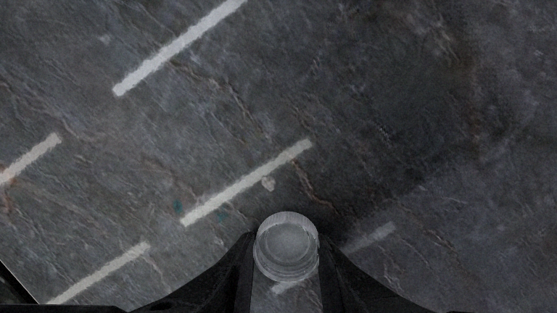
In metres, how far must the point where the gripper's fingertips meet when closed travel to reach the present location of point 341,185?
0.03

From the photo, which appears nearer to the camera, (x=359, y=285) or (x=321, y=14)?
(x=359, y=285)

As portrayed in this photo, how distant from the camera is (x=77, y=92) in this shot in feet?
0.47

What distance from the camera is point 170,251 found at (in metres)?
0.16

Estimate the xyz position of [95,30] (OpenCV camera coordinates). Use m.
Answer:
(-0.081, -0.056, 0.136)

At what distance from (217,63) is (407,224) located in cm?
11.7

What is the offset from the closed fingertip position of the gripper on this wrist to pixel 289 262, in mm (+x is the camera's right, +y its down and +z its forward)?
(2, 17, 9)

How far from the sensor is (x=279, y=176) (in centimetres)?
14.6

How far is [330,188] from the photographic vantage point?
0.480 feet

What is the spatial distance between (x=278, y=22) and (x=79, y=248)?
15.3 centimetres

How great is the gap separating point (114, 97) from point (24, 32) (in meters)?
0.05

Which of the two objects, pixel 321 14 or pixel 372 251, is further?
pixel 372 251

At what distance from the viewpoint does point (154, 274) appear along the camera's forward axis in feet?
0.54

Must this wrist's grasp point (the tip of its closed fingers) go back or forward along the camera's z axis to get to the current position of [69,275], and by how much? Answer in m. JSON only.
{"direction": "forward", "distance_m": 0.024}

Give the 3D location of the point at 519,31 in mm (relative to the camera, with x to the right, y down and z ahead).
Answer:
(99, -52, 126)

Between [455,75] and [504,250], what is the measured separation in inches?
3.51

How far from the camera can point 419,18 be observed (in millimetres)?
127

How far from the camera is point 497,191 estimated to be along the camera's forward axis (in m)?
0.14

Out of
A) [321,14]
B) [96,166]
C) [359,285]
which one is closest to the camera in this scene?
[359,285]

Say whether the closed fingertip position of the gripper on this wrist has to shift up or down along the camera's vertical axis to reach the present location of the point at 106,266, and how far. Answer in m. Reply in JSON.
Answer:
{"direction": "down", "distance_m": 0.024}

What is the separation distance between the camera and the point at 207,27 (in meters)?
0.13

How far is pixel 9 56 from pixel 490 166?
22.6 centimetres

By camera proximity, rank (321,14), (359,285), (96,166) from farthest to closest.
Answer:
(96,166), (321,14), (359,285)

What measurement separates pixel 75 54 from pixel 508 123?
0.642 ft

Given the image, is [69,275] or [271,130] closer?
[271,130]

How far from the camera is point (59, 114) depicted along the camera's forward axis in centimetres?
14.5

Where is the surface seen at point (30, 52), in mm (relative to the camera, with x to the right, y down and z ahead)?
(-113, -47, 139)
